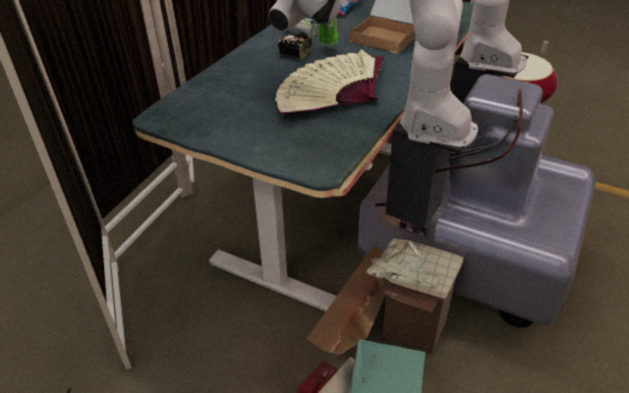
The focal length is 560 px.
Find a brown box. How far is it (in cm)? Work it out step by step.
Pixel: (426, 324)
Endpoints: (384, 317), (447, 316)
Apparent size = √((447 - 384)² + (317 - 316)²) = 63 px
Actual size ≈ 21.4 cm
Depth = focal length × actual size / apparent size = 560 × 21.4 / 63 = 190.2 cm
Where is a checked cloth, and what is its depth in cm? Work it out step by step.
Pixel: (418, 272)
Endpoints: (382, 254), (454, 279)
Apparent size = √((454 - 382)² + (279 - 254)²) = 76 px
Actual size ≈ 24.3 cm
Depth = focal length × actual size / apparent size = 560 × 24.3 / 76 = 179.1 cm
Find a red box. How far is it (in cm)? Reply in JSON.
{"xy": [323, 371], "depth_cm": 170.5}
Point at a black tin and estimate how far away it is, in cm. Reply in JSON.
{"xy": [296, 44], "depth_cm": 198.0}
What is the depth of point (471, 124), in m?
1.655
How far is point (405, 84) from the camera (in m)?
1.862
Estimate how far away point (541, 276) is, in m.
1.733
